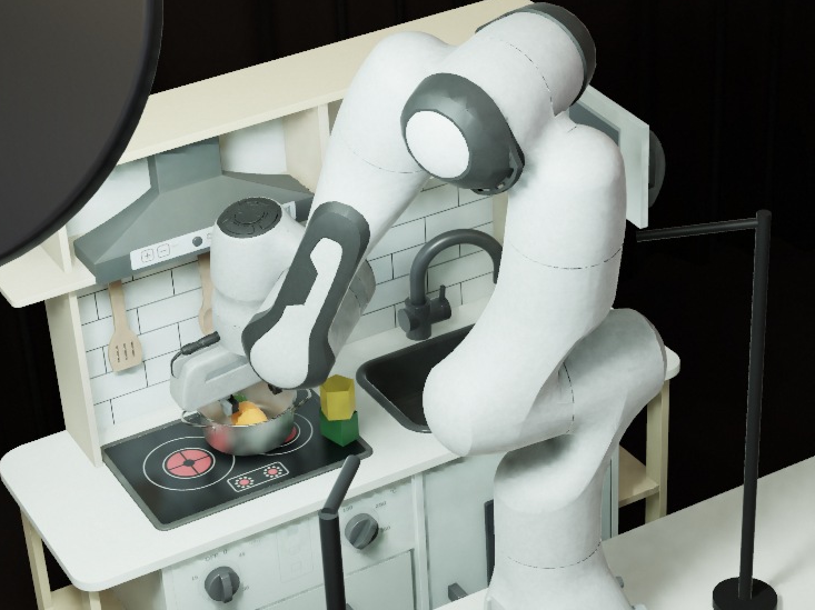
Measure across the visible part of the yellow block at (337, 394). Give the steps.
Actual size ≈ 5.3 cm
Opposite edges: (336, 374), (339, 419)
Size in pixels = √((339 - 336)² + (419 - 374)²) = 45 px
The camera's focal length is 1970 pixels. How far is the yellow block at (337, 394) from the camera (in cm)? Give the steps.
Distance from the camera = focal length · actual size / size in pixels = 1970 · 5.3 / 45 = 232.0 cm
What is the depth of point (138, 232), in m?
2.17
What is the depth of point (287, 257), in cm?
208.2
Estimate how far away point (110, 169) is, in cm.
115.7
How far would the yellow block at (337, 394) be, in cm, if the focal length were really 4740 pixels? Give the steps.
Distance from the camera = focal length · actual size / size in pixels = 4740 · 5.3 / 45 = 558.3 cm
